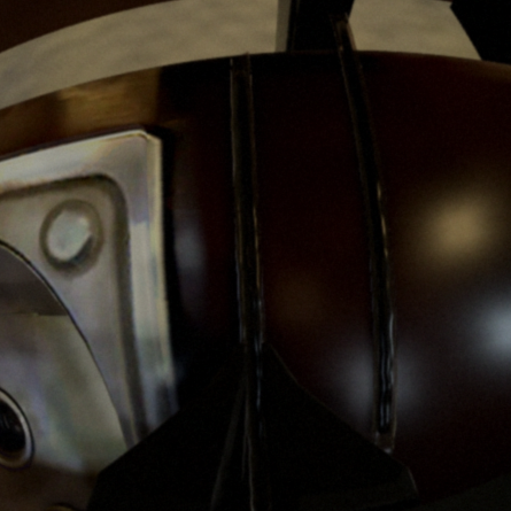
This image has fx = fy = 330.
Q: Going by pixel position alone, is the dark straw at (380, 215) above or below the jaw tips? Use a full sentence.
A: In the camera image, the dark straw at (380, 215) is above the jaw tips.
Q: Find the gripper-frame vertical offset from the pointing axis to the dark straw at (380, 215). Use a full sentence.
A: From the hand camera's perspective, the dark straw at (380, 215) is offset from the gripper centerline by 0.044 m up.
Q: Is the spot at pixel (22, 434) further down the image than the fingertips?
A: Yes.
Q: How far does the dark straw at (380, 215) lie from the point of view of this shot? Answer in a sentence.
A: The distance between the camera and the dark straw at (380, 215) comes out to 0.124 m.
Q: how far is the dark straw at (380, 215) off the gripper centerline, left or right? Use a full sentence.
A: The sideways correction needed to align the end effector with the dark straw at (380, 215) is 0.050 m to the right.
